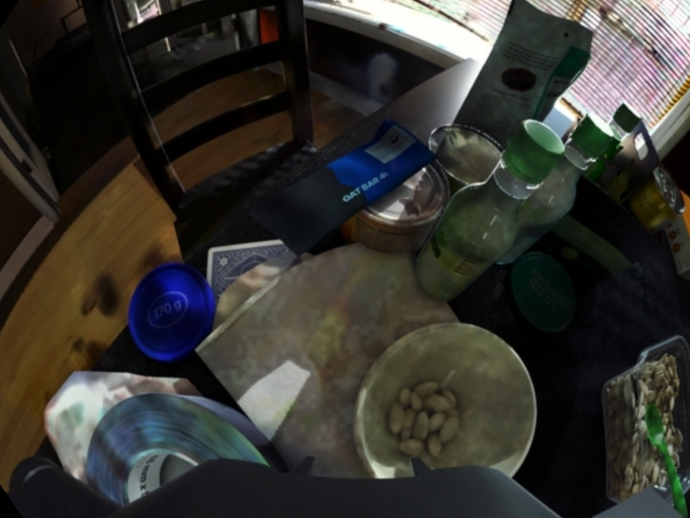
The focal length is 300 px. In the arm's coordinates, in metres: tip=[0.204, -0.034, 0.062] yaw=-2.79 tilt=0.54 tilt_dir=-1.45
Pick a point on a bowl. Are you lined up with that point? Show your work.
Bowl: at (479, 396)
Where the gripper would land: (350, 443)
Offset right in the image ≈ 0.092 m
Offset up in the image ≈ 0.030 m
Image right, in the arm's axes = (cos(yaw), sin(yaw)) = (cos(-2.79), sin(-2.79)) = (-0.939, -0.344)
Image up, in the arm's axes = (-sin(yaw), cos(yaw)) = (0.344, -0.939)
Move = offset right * image right + offset up * image up = 0.092 * (-0.939, -0.344) + 0.030 * (0.344, -0.939) = (-0.076, -0.060) m
Goal = tip + move = (0.204, -0.034) + (-0.076, -0.060) = (0.128, -0.094) m
Length of the move = sqrt((-0.076)^2 + (-0.060)^2) = 0.097 m
Lined up (within 0.02 m)? 0.097 >= 0.02, so no
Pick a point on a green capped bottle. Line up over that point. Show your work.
Green capped bottle: at (466, 250)
Where the gripper would land: (350, 443)
Offset right in the image ≈ 0.059 m
Offset up in the image ≈ 0.116 m
Image right, in the arm's axes = (cos(yaw), sin(yaw)) = (cos(-2.79), sin(-2.79)) = (-0.939, -0.344)
Image up, in the arm's axes = (-sin(yaw), cos(yaw)) = (0.344, -0.939)
Move = offset right * image right + offset up * image up = 0.059 * (-0.939, -0.344) + 0.116 * (0.344, -0.939) = (-0.015, -0.129) m
Goal = tip + move = (0.204, -0.034) + (-0.015, -0.129) = (0.189, -0.163) m
Length of the move = sqrt((-0.015)^2 + (-0.129)^2) = 0.130 m
Lined up to begin with (within 0.02 m)? 0.130 >= 0.02, so no
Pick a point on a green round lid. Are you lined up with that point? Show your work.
Green round lid: at (554, 291)
Where the gripper would land: (350, 443)
Offset right in the image ≈ 0.204 m
Offset up in the image ≈ 0.123 m
Image right, in the arm's axes = (cos(yaw), sin(yaw)) = (cos(-2.79), sin(-2.79)) = (-0.939, -0.344)
Image up, in the arm's axes = (-sin(yaw), cos(yaw)) = (0.344, -0.939)
Move = offset right * image right + offset up * image up = 0.204 * (-0.939, -0.344) + 0.123 * (0.344, -0.939) = (-0.149, -0.186) m
Goal = tip + move = (0.204, -0.034) + (-0.149, -0.186) = (0.055, -0.220) m
Length of the move = sqrt((-0.149)^2 + (-0.186)^2) = 0.238 m
Lined up (within 0.02 m)? 0.238 >= 0.02, so no
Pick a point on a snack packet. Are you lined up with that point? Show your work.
Snack packet: at (339, 197)
Where the gripper would land: (350, 443)
Offset right in the image ≈ -0.016 m
Offset up in the image ≈ 0.159 m
Image right, in the arm's axes = (cos(yaw), sin(yaw)) = (cos(-2.79), sin(-2.79)) = (-0.939, -0.344)
Image up, in the arm's axes = (-sin(yaw), cos(yaw)) = (0.344, -0.939)
Move = offset right * image right + offset up * image up = -0.016 * (-0.939, -0.344) + 0.159 * (0.344, -0.939) = (0.070, -0.144) m
Goal = tip + move = (0.204, -0.034) + (0.070, -0.144) = (0.274, -0.178) m
Length of the move = sqrt(0.070^2 + (-0.144)^2) = 0.160 m
Lined up (within 0.02 m)? 0.160 >= 0.02, so no
